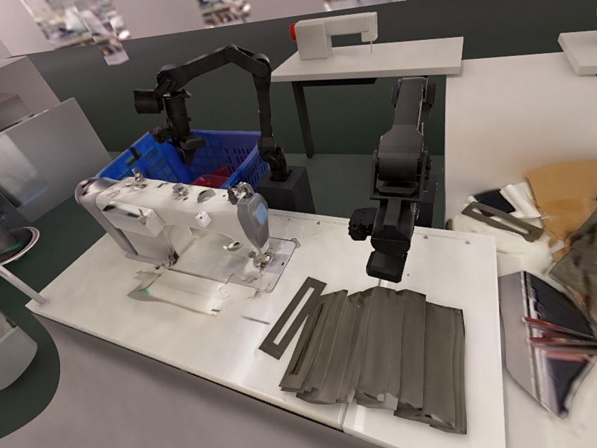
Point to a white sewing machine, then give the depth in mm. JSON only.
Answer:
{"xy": [185, 228], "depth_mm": 913}

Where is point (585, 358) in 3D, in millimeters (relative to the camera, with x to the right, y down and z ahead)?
(542, 252, 553)

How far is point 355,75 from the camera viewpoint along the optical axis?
173.0 centimetres

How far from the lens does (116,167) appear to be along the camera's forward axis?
56.64 inches

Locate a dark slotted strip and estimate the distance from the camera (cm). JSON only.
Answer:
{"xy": [275, 348], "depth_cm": 64.7}

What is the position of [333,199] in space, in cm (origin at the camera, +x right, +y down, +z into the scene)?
(24.3, -16.7, 209.9)

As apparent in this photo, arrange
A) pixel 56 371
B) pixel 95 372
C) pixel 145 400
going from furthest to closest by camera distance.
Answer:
1. pixel 56 371
2. pixel 95 372
3. pixel 145 400

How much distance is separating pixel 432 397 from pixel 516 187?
27.99 inches

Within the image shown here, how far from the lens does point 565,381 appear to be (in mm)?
534

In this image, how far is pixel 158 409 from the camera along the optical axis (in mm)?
835

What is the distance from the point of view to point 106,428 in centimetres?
89.8

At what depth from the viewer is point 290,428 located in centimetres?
61.0

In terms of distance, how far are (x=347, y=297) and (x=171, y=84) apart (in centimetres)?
72.0

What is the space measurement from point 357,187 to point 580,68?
1.260 m

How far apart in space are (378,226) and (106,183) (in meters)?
0.807

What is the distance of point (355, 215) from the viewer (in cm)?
58.2

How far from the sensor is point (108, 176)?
1.404 meters

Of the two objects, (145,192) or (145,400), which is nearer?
(145,192)

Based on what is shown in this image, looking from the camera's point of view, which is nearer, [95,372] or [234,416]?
[234,416]
